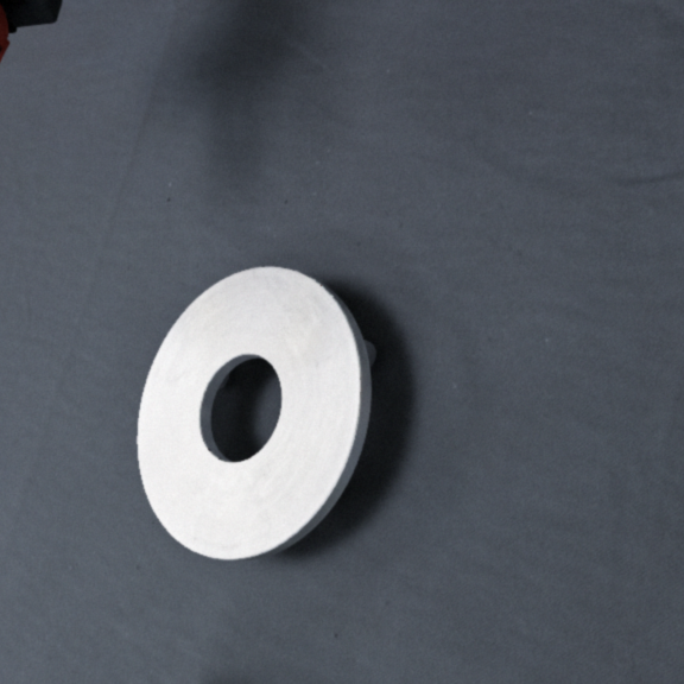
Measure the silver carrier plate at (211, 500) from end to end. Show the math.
Actual span ≈ 13.5 cm
Endpoints: (207, 556), (301, 273)
Span in pixels = √((301 − 207)² + (556 − 273)²) = 298 px
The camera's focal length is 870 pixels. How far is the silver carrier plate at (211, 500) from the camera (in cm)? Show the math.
Depth = focal length × actual span ÷ span in pixels = 870 × 13.5 ÷ 298 = 39.4 cm
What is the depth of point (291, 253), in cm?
45.8
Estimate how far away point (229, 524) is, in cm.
38.9
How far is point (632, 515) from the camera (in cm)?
32.5
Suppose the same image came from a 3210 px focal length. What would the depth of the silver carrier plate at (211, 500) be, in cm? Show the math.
Depth = focal length × actual span ÷ span in pixels = 3210 × 13.5 ÷ 298 = 145.4 cm
